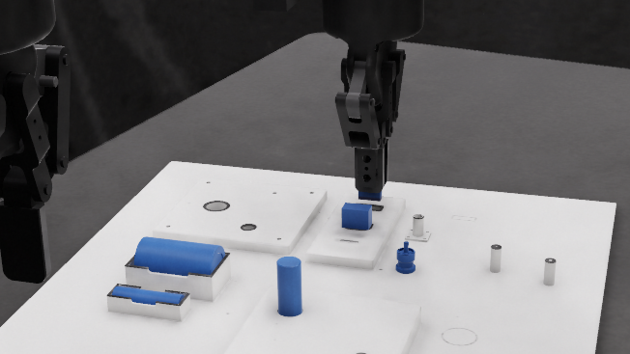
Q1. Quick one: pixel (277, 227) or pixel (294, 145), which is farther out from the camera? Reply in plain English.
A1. Pixel (294, 145) is the farther one.

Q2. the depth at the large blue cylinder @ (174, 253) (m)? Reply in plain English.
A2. I'd estimate 0.843 metres.

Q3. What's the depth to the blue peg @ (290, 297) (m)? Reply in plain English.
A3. 0.786 metres.

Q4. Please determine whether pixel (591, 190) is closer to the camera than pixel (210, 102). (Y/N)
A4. Y

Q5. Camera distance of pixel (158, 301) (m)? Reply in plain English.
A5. Maybe 0.813 metres.

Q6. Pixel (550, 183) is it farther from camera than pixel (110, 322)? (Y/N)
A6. Y

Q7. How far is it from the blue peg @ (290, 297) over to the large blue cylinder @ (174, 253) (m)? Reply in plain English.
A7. Best guess: 0.103 metres.

